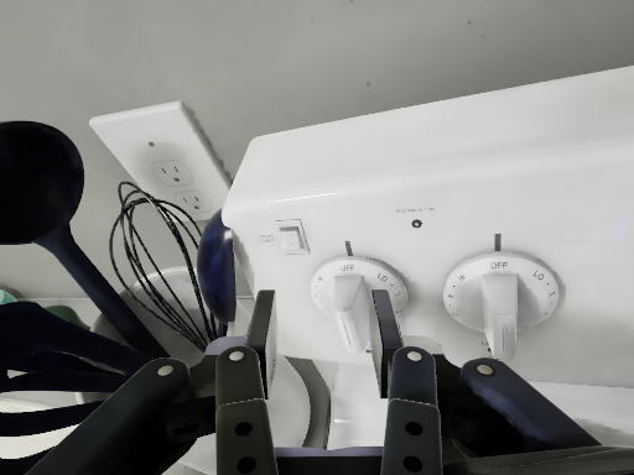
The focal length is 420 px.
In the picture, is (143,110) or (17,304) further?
(143,110)

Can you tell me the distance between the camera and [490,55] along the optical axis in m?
0.25

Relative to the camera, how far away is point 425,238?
8.23 inches

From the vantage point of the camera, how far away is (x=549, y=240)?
0.638ft

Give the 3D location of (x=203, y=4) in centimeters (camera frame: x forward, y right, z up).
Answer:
(24.8, -6.6, 13.6)

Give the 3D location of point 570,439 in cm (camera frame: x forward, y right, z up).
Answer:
(9.5, 5.6, -4.5)

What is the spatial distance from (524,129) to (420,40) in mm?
92

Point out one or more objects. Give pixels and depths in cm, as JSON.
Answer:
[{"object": "wire whisk", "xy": [181, 325], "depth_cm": 29.6}, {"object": "stove knob", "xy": [500, 309], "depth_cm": 18.5}, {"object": "light switch", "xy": [291, 235], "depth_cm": 22.3}, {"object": "dark slotted utensil", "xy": [32, 328], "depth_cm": 19.1}, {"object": "dark ladle", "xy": [41, 165], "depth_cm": 29.1}, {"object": "dark blue kitchenware", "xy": [211, 261], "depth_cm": 24.3}]

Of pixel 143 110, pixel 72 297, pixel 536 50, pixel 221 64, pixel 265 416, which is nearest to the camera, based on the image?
pixel 265 416

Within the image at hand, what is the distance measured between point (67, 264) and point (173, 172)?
0.11 m

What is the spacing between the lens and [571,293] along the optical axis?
0.686ft

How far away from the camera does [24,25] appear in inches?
10.92

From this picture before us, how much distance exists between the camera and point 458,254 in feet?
0.69

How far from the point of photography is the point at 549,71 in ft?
0.81

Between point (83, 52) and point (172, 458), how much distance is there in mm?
278

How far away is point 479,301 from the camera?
8.31 inches

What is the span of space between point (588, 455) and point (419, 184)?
0.425ft

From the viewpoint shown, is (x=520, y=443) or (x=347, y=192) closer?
(x=520, y=443)
